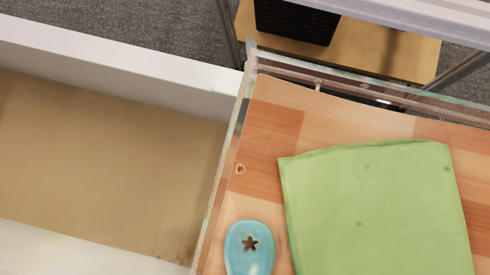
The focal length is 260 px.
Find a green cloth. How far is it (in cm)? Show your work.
Location: (373, 246)
Opposite edges: (291, 254), (465, 224)
Apparent size = √((465 - 291)² + (254 - 224)²) = 177 px
Physical size ≈ 10.3 cm
Depth = focal length · physical size / apparent size = 260 · 10.3 / 177 = 15.1 cm
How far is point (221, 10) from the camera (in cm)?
43.4
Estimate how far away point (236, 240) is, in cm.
14.3
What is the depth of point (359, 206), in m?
0.15
